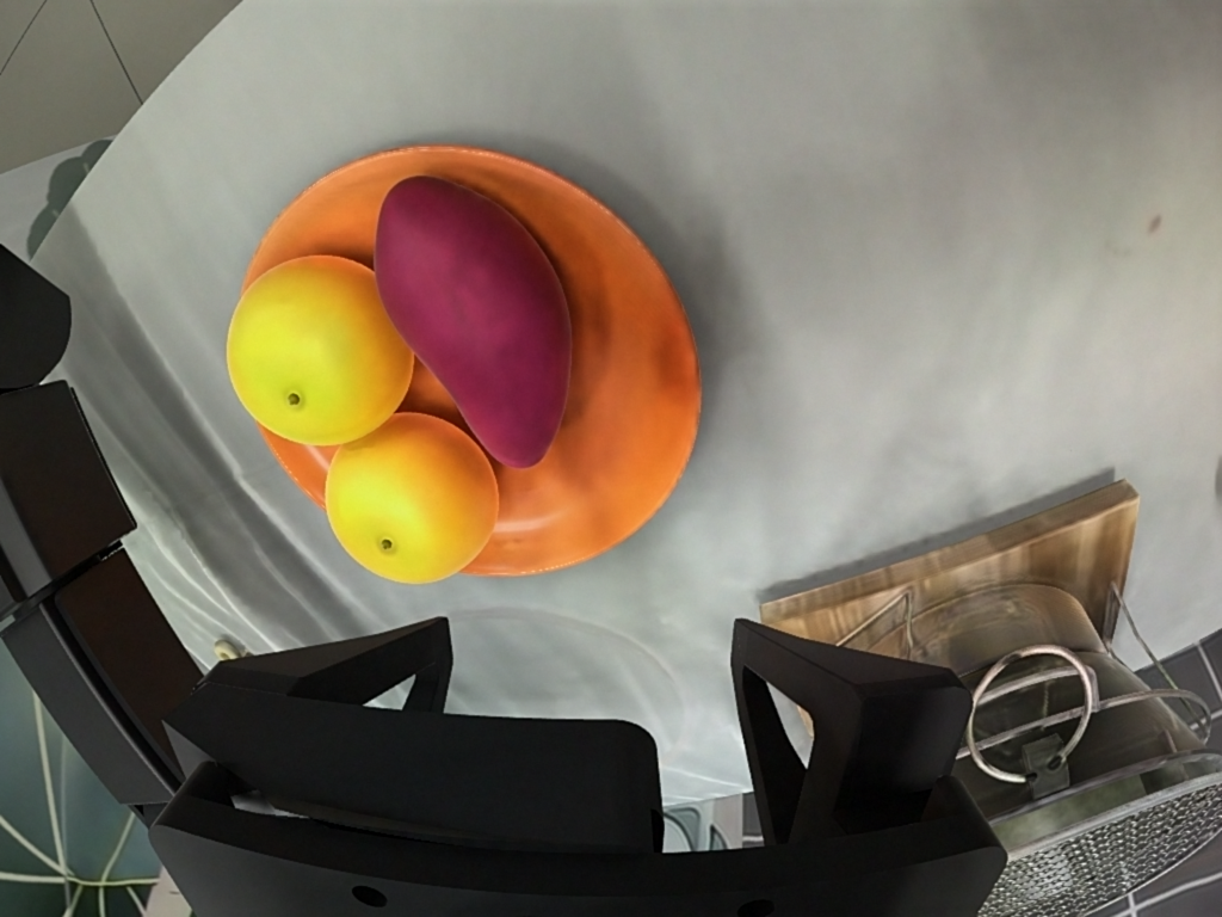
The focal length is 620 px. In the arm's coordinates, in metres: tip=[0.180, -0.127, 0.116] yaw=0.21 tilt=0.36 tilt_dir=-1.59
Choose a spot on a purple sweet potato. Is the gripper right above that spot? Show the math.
Purple sweet potato: pixel (500, 350)
Going straight down, the gripper lands at: (622, 407)
Error right in the image ≈ -0.034 m
Error up in the image ≈ 0.049 m
Image right, in the arm's axes = (cos(yaw), sin(yaw)) = (cos(0.21), sin(0.21)) = (0.978, 0.208)
Image up, in the arm's axes = (-sin(yaw), cos(yaw)) = (-0.208, 0.978)
Move = error right * image right + error up * image up = -0.034 * (0.978, 0.208) + 0.049 * (-0.208, 0.978) = (-0.043, 0.041) m
Target = tip + move = (0.180, -0.127) + (-0.043, 0.041) = (0.137, -0.086) m
Length of the move = sqrt((-0.043)^2 + 0.041^2) = 0.059 m
Lined up (within 0.02 m)? 0.059 >= 0.02, so no
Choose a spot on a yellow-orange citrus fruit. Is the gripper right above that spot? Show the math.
Yellow-orange citrus fruit: pixel (290, 330)
Going straight down, the gripper lands at: (622, 407)
Error right in the image ≈ -0.106 m
Error up in the image ≈ 0.058 m
Image right, in the arm's axes = (cos(yaw), sin(yaw)) = (cos(0.21), sin(0.21)) = (0.978, 0.208)
Image up, in the arm's axes = (-sin(yaw), cos(yaw)) = (-0.208, 0.978)
Move = error right * image right + error up * image up = -0.106 * (0.978, 0.208) + 0.058 * (-0.208, 0.978) = (-0.116, 0.035) m
Target = tip + move = (0.180, -0.127) + (-0.116, 0.035) = (0.064, -0.092) m
Length of the move = sqrt((-0.116)^2 + 0.035^2) = 0.121 m
Lined up (within 0.02 m)? 0.121 >= 0.02, so no
